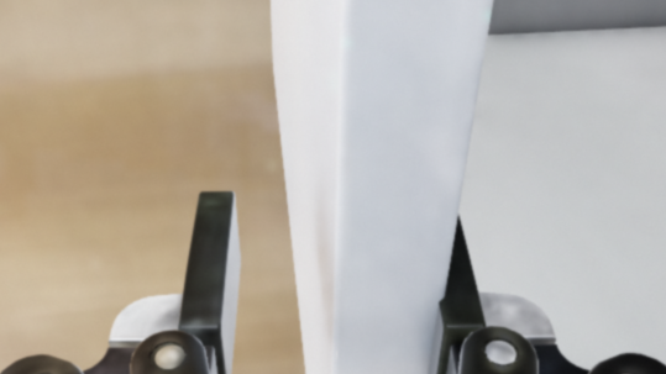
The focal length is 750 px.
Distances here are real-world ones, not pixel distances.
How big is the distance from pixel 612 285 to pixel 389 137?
16.4 centimetres

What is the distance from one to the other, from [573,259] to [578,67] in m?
0.127

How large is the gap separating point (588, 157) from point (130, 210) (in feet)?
1.217

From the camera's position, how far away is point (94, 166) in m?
0.534

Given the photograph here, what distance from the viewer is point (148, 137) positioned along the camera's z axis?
0.524m

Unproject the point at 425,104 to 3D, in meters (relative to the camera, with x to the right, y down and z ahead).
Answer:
(0.013, -0.011, 0.103)

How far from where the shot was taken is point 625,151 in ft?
0.978

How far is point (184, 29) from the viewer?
474 mm

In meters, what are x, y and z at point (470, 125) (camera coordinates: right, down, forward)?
(0.019, -0.009, 0.106)

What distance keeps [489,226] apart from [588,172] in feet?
0.172

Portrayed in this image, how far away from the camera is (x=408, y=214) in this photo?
116mm

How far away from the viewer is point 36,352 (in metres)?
0.656

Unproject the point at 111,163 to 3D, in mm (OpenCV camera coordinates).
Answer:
(-159, -17, 535)

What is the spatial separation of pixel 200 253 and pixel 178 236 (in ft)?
1.512

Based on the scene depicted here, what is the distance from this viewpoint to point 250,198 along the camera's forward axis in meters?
0.571

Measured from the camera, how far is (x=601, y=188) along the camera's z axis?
0.920 feet

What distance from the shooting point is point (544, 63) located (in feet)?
1.143
